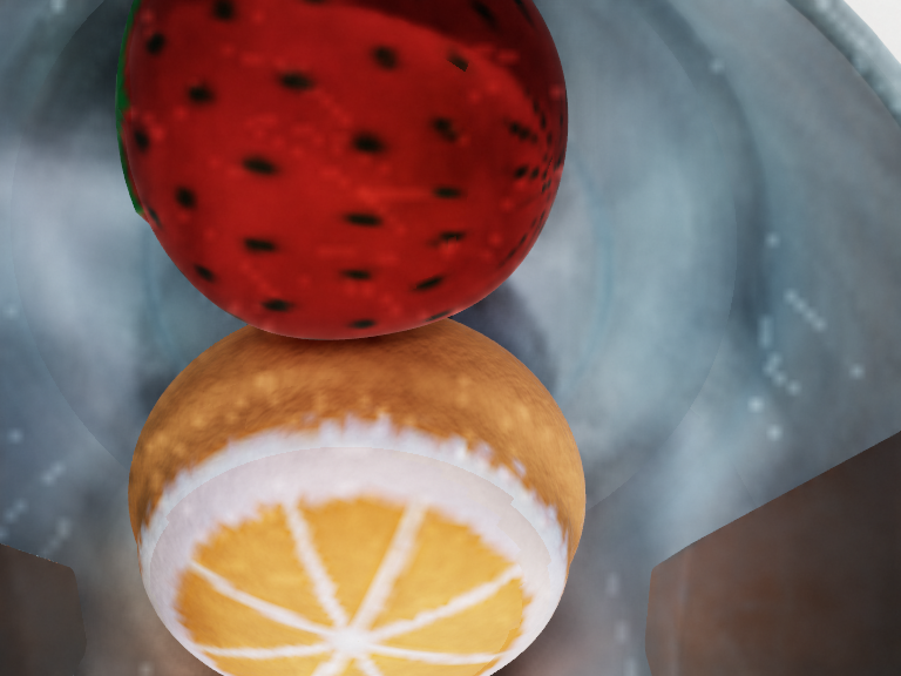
What lateral correction lines the TCP up with point (777, 342)? Measure in m. right: 0.051
What lateral correction lines the TCP up with point (577, 417)? Measure in m. right: 0.029
What lateral correction lines the TCP up with point (597, 202)? Measure in m. right: 0.029
What depth would a depth sensor at the camera report for point (577, 417)? Measure in m. Digits only. 0.137
